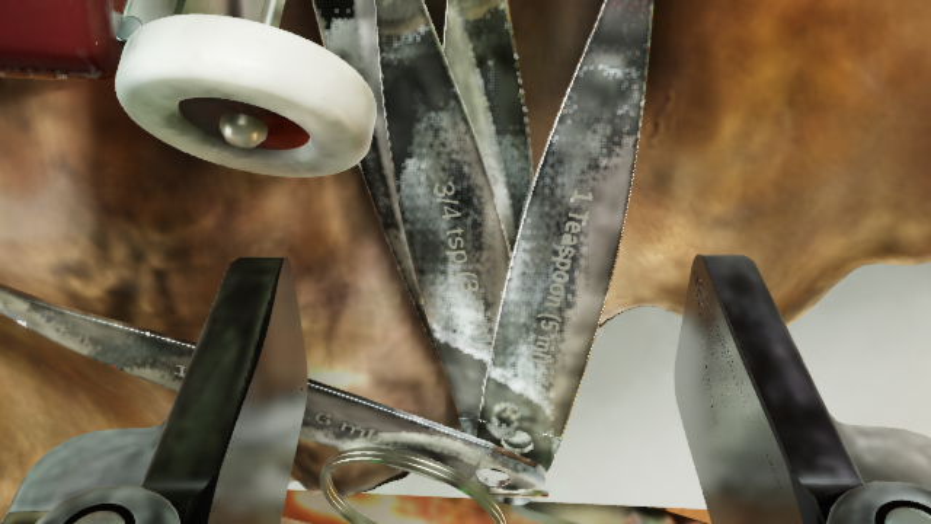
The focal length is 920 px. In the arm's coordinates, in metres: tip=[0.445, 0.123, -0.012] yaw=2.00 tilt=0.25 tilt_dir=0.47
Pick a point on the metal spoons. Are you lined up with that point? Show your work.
Metal spoons: pixel (466, 239)
Where the gripper would land: (488, 246)
Error right in the image ≈ -0.003 m
Error up in the image ≈ 0.000 m
Image right, in the arm's axes = (cos(yaw), sin(yaw)) = (cos(2.00), sin(2.00)) = (-0.416, 0.909)
Image up, in the arm's axes = (-sin(yaw), cos(yaw)) = (-0.909, -0.416)
Move = error right × image right + error up × image up = -0.003 × (-0.416, 0.909) + 0.000 × (-0.909, -0.416) = (0.001, -0.003) m
Goal = tip + move = (0.445, 0.123) + (0.001, -0.003) = (0.446, 0.120) m
Length of the move = √(0.001² + (-0.003)²) = 0.003 m
Lined up (within 0.02 m)? 0.003 < 0.02, so yes
